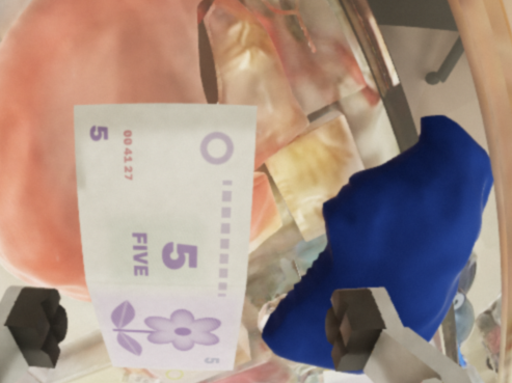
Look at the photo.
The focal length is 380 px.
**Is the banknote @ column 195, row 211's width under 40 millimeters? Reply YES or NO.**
NO

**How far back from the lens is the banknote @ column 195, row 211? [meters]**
about 0.135 meters

